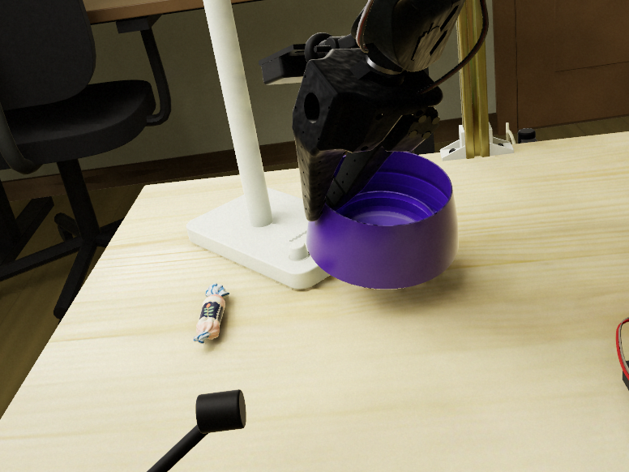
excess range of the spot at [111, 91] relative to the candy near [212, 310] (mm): 1529
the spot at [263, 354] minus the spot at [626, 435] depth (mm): 95
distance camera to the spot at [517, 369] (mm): 377
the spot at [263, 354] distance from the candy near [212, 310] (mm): 47
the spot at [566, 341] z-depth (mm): 391
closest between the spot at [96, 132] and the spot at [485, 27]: spot at [485, 27]
